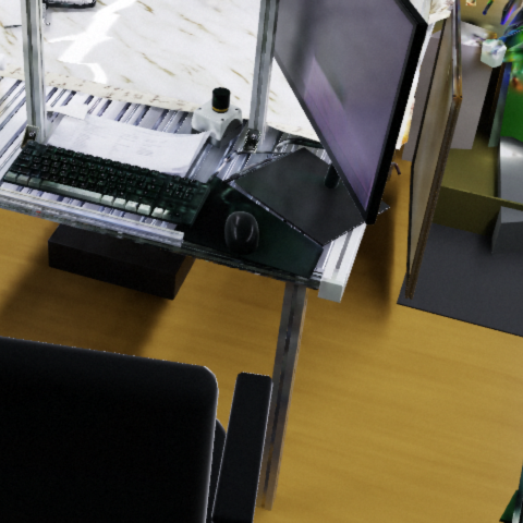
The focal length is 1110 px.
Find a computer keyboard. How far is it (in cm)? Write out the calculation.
Pixel: (132, 198)
Edge pixels: (15, 160), (202, 206)
Size in pixels = √((202 − 15)² + (206 − 160)²) = 193 px
Physical size ≈ 36.4 cm
Depth = focal length × physical size ÷ size in pixels = 1110 × 36.4 ÷ 193 = 209.3 cm
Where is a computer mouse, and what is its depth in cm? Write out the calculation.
Pixel: (246, 233)
Edge pixels: (224, 233), (259, 233)
Size in pixels = 259 − 224 = 35 px
Physical size ≈ 6.1 cm
Depth = focal length × physical size ÷ size in pixels = 1110 × 6.1 ÷ 35 = 193.5 cm
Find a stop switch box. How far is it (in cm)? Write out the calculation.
Pixel: (213, 113)
Edge pixels: (202, 105), (237, 136)
Size in pixels = √((237 − 202)² + (136 − 105)²) = 47 px
Physical size ≈ 9.3 cm
Depth = focal length × physical size ÷ size in pixels = 1110 × 9.3 ÷ 47 = 219.6 cm
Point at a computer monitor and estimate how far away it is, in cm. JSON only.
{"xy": [325, 46], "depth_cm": 190.3}
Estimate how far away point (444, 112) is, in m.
2.70
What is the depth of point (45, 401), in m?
1.26
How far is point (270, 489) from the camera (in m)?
2.41
